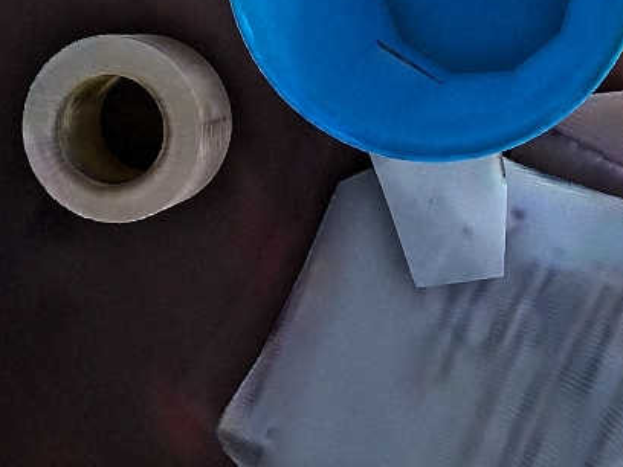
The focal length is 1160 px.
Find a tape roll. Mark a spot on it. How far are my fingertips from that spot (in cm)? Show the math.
Where the fingertips would meet: pixel (283, 184), depth ≈ 10.2 cm
Tape roll: pixel (69, 77), depth ≈ 28.4 cm
Ahead = object depth - fingertip depth = 28.4 - 10.2 = 18.2 cm
Right of the fingertips ≈ -7.3 cm
Down from the fingertips ≈ -1.3 cm
Total distance = √(ahead² + right² + down²) = √(18.2² + (-7.3)² + (-1.3)²) = 19.7 cm
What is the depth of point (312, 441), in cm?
30.4
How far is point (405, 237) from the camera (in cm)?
28.7
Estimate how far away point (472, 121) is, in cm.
22.4
